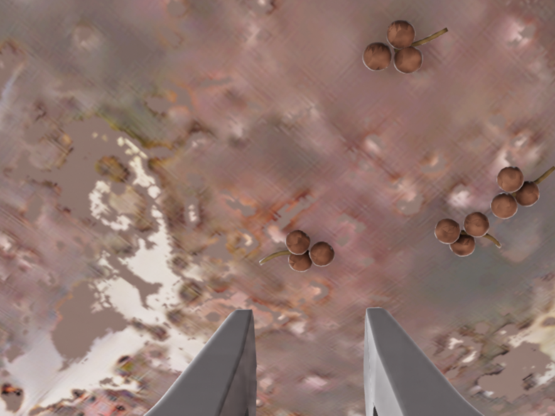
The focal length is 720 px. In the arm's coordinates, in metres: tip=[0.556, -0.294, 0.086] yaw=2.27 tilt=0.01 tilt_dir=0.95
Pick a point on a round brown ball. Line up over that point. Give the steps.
Round brown ball: pixel (317, 253)
Where the gripper would land: (307, 246)
Gap right in the picture ≈ 0.002 m
Gap up in the picture ≈ 0.001 m
Picture right, in the arm's axes = (cos(yaw), sin(yaw)) = (cos(2.27), sin(2.27)) = (-0.644, 0.765)
Picture up, in the arm's axes = (-sin(yaw), cos(yaw)) = (-0.765, -0.644)
Move = gap right · picture right + gap up · picture up = 0.002 · (-0.644, 0.765) + 0.001 · (-0.765, -0.644) = (-0.002, 0.001) m
New position = tip + move = (0.556, -0.294) + (-0.002, 0.001) = (0.554, -0.293) m
Distance to move = √((-0.002)² + 0.001²) = 0.002 m
Already lined up (within 0.02 m)? 0.002 < 0.02, so yes
